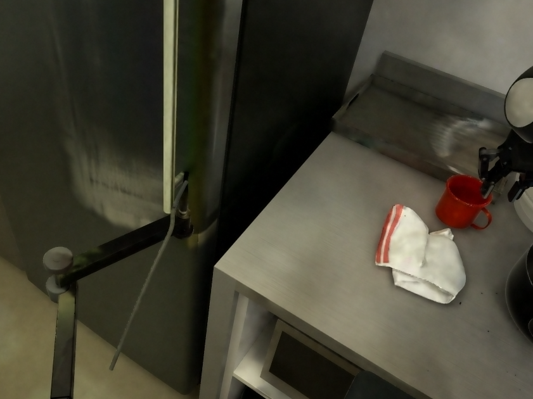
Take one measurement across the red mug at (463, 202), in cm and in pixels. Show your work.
True span ≈ 11.3 cm
Opposite edges: (462, 228), (465, 174)
Span in the image = √((465 - 462)² + (228 - 174)²) = 54 px
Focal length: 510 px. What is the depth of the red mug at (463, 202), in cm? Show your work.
Depth = focal length × true span / span in the image = 510 × 11.3 / 54 = 106.7 cm
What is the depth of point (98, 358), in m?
1.790
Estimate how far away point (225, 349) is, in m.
1.172
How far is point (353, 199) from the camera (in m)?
1.113
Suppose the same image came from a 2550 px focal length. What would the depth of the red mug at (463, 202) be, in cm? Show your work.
Depth = focal length × true span / span in the image = 2550 × 11.3 / 54 = 533.6 cm
